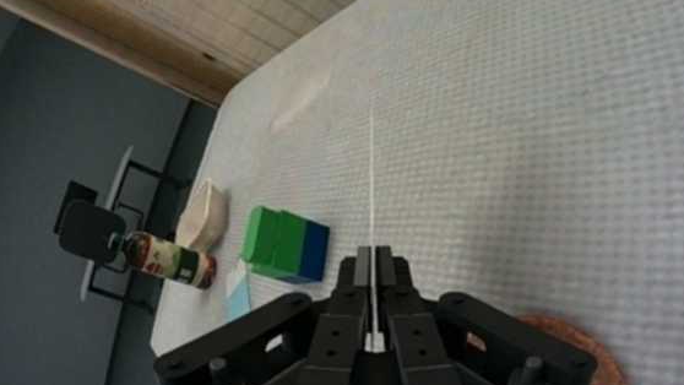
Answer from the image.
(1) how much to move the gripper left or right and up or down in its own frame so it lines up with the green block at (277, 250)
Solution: 95 mm to the left, then 101 mm down.
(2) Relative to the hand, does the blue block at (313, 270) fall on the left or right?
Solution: Left.
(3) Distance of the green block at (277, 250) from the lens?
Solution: 421 mm.
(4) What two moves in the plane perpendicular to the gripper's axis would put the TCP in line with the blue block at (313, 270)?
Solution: 62 mm to the left, then 131 mm down.
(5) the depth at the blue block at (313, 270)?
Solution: 441 mm.
